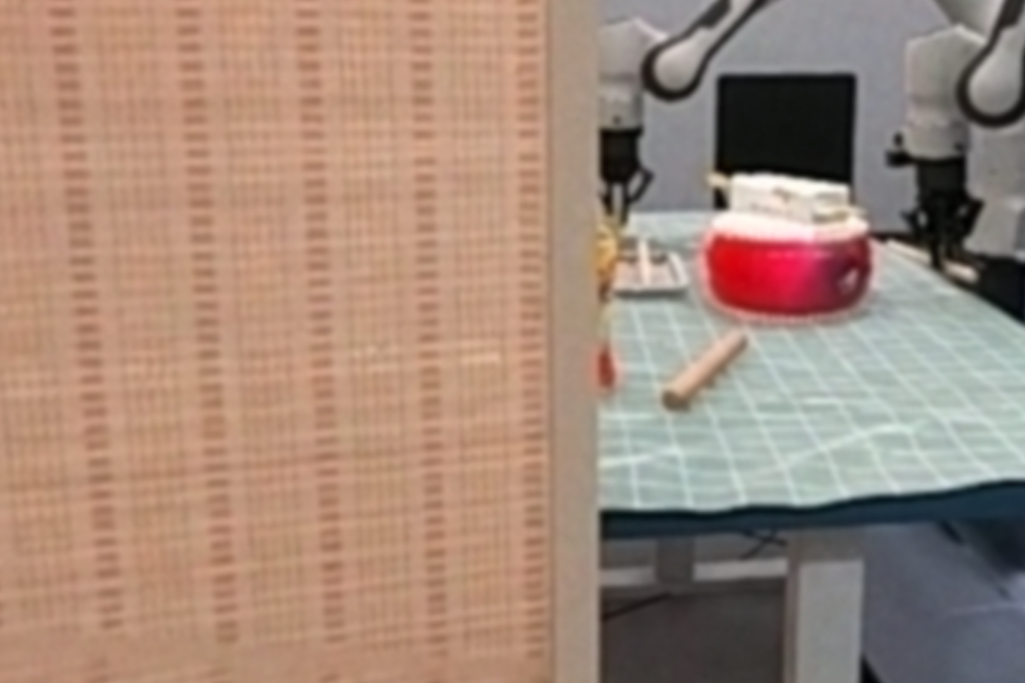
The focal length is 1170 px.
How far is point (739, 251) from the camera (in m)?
1.59
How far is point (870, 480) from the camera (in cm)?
106.8
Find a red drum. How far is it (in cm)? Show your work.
Position in the image: (803, 263)
Opposite edges: (704, 268), (872, 268)
Span in pixels = 872 - 704 = 168 px
Physical span: about 23.2 cm
Depth = focal length * physical span / span in pixels = 1170 * 23.2 / 168 = 161.6 cm
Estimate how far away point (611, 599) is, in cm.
233.1
